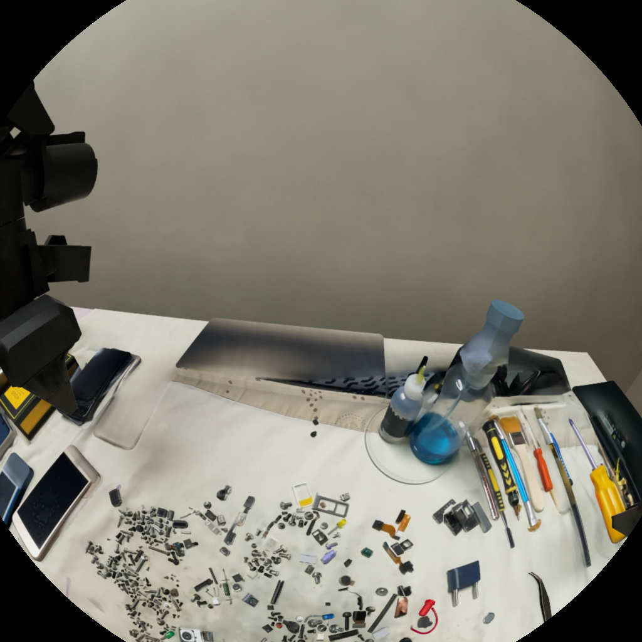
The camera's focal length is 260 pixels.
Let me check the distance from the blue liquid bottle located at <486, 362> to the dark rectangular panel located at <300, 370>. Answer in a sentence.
A string stretched from the blue liquid bottle located at <486, 362> to the dark rectangular panel located at <300, 370> would measure 22.7 cm.
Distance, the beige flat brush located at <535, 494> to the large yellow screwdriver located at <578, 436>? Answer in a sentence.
Taking depth into account, the beige flat brush located at <535, 494> and the large yellow screwdriver located at <578, 436> are 8.6 cm apart.
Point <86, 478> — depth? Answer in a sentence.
Seen from the camera, point <86, 478> lies at a depth of 15.7 cm.
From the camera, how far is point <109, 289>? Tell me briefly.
Looking through the camera, point <109, 289> is about 60.9 cm away.
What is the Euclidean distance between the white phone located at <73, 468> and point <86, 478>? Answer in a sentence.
The estimated distance from point <86, 478> to the white phone located at <73, 468> is 2.8 cm.
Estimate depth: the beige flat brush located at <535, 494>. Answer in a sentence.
Along the camera's viewing axis, the beige flat brush located at <535, 494> is 17.4 cm out.
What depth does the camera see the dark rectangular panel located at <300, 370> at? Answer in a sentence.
The camera sees the dark rectangular panel located at <300, 370> at a depth of 33.3 cm.
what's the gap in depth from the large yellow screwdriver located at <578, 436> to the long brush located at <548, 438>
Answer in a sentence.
Taking the large yellow screwdriver located at <578, 436> as the reference, the long brush located at <548, 438> is farther away by 6.5 cm.
